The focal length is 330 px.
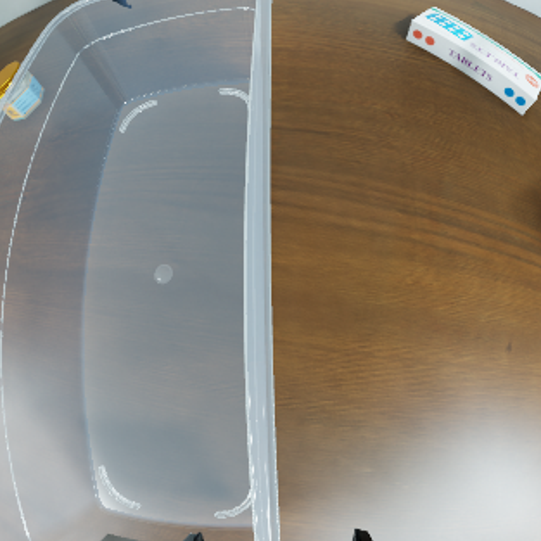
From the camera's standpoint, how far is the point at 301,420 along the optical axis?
159 mm

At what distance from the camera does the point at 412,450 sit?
0.149m

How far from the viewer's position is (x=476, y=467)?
0.463 ft

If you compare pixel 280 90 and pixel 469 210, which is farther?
pixel 280 90

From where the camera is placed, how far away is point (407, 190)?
0.621ft

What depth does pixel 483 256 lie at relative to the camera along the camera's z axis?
0.175 metres

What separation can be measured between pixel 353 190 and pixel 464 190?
7.6 cm

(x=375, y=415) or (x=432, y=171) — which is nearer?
(x=375, y=415)

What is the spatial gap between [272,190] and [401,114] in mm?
112

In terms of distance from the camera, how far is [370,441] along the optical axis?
0.153 m

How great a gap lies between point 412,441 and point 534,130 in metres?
0.269

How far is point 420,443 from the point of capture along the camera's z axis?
15.0 cm

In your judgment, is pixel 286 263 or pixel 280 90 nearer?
pixel 286 263

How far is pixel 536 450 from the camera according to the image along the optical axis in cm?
13.8

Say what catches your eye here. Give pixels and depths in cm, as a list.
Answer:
- clear plastic container [56, 417]: 14.1 cm

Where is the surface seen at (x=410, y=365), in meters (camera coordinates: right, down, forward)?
(0.076, 0.050, 0.162)

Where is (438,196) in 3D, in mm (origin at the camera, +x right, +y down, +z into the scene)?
(104, -51, 187)

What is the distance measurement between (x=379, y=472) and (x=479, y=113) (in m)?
0.269
